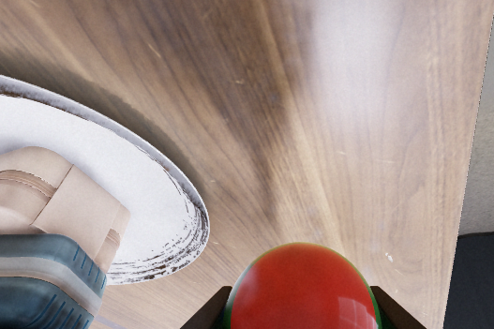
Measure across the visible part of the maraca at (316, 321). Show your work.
Actual size ≈ 5.1 cm
Endpoints: (223, 321), (381, 321)
Apparent size = 381 − 223 = 158 px
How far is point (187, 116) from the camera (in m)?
0.196
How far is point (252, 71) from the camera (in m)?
0.175
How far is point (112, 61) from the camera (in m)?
0.169
